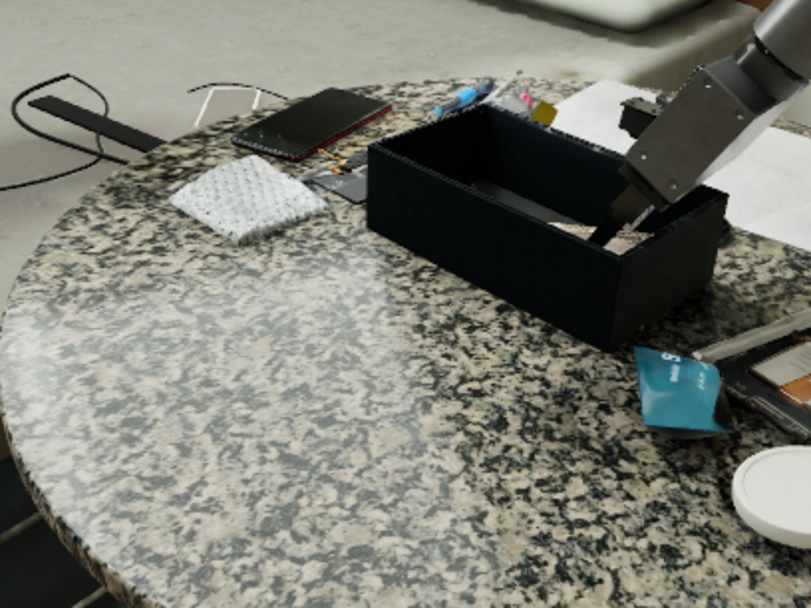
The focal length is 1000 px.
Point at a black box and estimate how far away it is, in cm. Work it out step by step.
Pixel: (507, 247)
Edges: (368, 159), (701, 286)
Span in the image = √((701 − 368)² + (286 − 159)²) = 356 px
Real span ≈ 26.3 cm
Distance from the camera = focal length × real span / span in the image = 1000 × 26.3 / 356 = 73.9 cm
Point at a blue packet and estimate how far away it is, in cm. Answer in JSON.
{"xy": [668, 388], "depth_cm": 58.4}
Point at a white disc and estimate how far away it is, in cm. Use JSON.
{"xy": [794, 499], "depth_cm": 52.5}
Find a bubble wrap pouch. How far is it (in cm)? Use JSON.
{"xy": [251, 209], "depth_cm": 78.9}
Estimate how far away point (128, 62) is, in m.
1.68
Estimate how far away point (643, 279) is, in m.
0.66
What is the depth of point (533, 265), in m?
0.68
